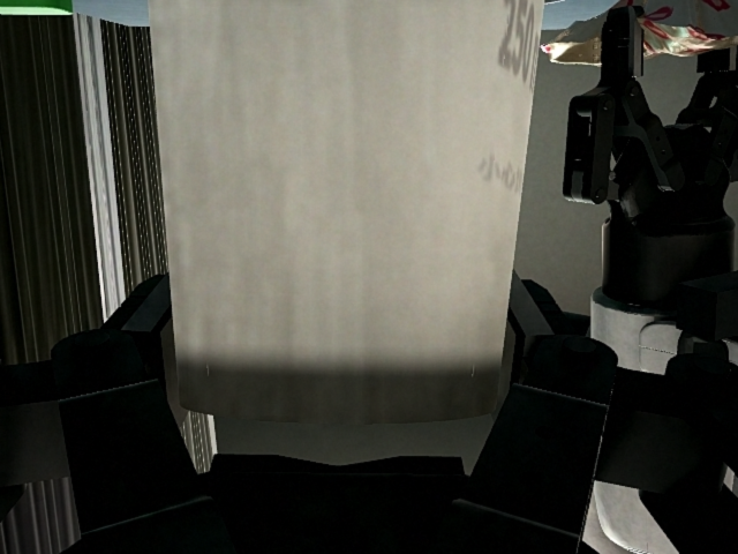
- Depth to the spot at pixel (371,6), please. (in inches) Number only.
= 3.7
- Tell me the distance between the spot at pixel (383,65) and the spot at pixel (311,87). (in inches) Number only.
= 0.4
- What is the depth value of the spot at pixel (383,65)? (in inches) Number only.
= 3.7
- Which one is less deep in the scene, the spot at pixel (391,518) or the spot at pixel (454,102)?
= spot at pixel (391,518)
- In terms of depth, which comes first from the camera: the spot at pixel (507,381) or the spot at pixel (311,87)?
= spot at pixel (311,87)
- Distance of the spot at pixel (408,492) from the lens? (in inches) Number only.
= 3.2
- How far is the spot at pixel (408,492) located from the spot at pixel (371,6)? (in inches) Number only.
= 2.4
